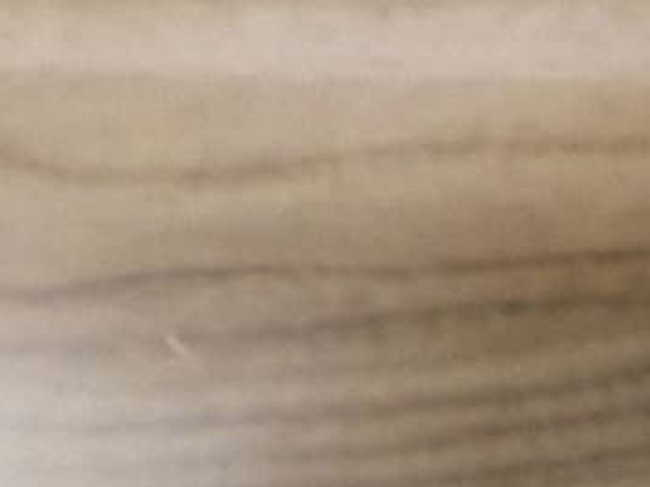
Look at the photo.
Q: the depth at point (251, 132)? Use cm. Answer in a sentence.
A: From where the picture was taken, point (251, 132) is about 18.7 cm away.
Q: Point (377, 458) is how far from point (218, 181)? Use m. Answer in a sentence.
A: A straight line from point (218, 181) to point (377, 458) would be 0.047 m long.
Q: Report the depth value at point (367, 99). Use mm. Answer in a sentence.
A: The depth of point (367, 99) is 186 mm.
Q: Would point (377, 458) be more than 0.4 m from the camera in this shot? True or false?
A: false
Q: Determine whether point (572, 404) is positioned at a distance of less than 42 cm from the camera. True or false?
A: true
